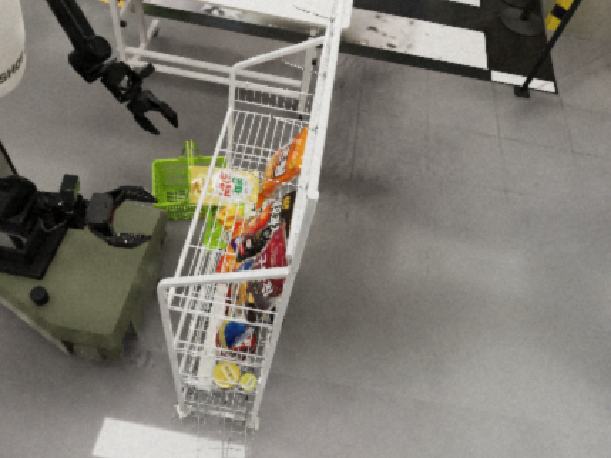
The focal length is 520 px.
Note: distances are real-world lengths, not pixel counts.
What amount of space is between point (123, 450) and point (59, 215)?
3.372ft

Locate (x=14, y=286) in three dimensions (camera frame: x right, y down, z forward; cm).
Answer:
(-101.6, 20.0, 180.0)

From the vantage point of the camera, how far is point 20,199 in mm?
1149

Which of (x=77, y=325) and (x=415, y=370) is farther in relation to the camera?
(x=415, y=370)

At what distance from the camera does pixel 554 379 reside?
2.169m

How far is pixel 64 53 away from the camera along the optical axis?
2.850 metres

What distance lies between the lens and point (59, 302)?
5.874 ft

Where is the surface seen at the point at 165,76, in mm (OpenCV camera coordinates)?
(-787, -864, 2848)

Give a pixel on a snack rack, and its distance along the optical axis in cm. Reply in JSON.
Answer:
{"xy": [315, 151], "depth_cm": 78.2}

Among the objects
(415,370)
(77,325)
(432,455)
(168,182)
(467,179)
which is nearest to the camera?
(77,325)

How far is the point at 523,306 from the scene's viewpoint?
2333mm

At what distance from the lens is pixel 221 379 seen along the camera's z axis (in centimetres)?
159.0

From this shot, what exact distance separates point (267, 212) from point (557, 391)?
1595 millimetres

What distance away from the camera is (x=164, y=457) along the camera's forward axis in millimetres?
1834

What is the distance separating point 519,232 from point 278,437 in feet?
4.924

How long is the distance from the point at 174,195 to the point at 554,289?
180.5 cm

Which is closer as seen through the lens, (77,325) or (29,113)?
(77,325)

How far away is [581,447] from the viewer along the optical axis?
2035 millimetres
